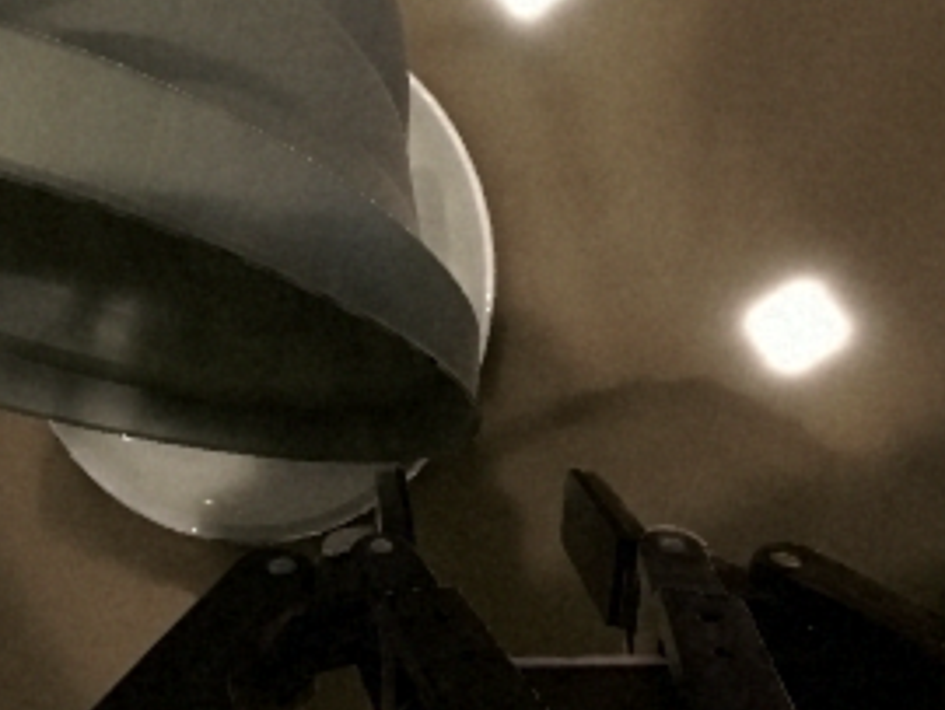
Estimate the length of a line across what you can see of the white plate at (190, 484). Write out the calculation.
Physical span: about 3.7 cm
Edge pixels: (227, 541), (236, 455)
Apparent span = sqrt((236 - 227)^2 + (541 - 455)^2) = 86 px
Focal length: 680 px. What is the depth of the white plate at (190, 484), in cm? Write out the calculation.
Distance from the camera = focal length * physical span / apparent span = 680 * 3.7 / 86 = 29.3 cm
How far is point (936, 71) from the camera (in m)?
0.219
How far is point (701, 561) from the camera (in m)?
0.122
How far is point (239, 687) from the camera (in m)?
0.099
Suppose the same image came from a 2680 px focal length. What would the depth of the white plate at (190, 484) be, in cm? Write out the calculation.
Distance from the camera = focal length * physical span / apparent span = 2680 * 3.7 / 86 = 115.3 cm
